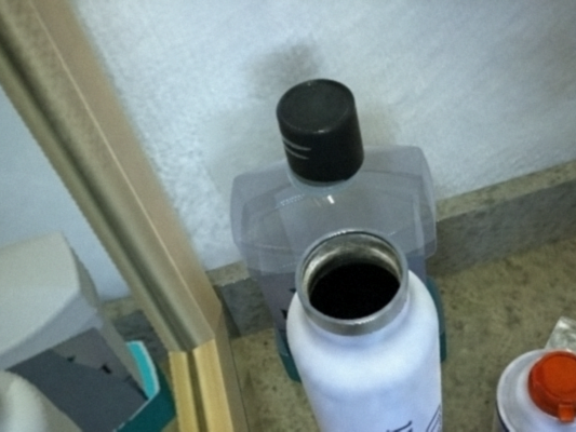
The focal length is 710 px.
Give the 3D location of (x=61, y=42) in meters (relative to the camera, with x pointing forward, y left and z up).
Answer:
(0.283, 0.090, 0.069)

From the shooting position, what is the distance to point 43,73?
269 mm

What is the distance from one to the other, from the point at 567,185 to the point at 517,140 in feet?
0.196

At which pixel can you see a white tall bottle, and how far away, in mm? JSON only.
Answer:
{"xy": [380, 345], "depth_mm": 316}

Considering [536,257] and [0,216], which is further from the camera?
[536,257]

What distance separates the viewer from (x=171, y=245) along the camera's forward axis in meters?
0.392

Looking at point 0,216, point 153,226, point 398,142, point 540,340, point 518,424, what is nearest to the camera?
point 0,216

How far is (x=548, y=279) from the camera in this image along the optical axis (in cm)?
57.8

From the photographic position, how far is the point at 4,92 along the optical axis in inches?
9.35

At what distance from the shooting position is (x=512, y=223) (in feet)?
1.843

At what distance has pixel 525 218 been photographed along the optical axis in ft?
1.843

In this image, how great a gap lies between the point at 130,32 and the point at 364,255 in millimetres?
173

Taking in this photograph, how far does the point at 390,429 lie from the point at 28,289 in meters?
0.216

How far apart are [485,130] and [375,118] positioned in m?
0.088

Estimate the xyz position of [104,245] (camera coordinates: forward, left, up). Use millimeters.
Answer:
(306, 79, -13)

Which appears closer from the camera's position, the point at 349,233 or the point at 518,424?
the point at 349,233

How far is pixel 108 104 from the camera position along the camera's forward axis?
34.0 cm

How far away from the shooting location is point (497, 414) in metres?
0.405
